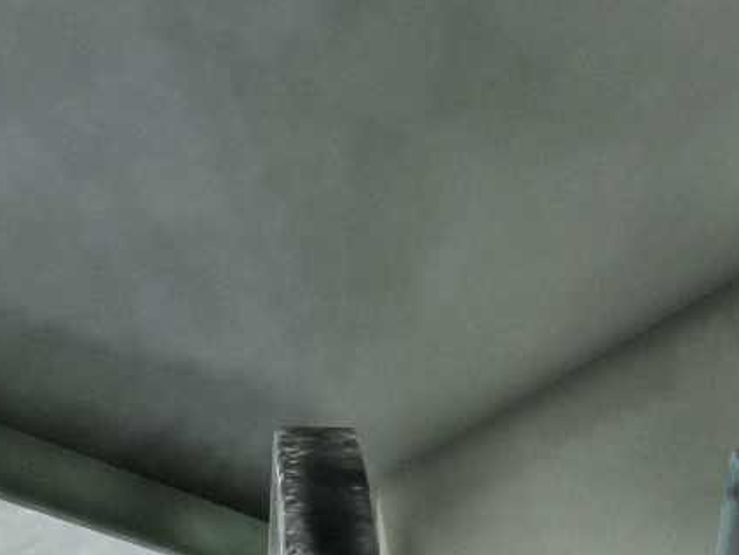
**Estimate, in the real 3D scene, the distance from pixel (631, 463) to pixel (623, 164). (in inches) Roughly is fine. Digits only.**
3

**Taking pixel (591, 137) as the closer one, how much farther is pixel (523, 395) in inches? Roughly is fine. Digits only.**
3

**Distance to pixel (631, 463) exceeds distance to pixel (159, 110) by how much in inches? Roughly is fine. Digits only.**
3

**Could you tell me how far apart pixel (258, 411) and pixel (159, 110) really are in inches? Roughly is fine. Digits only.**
4

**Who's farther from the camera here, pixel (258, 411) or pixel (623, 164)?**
pixel (258, 411)

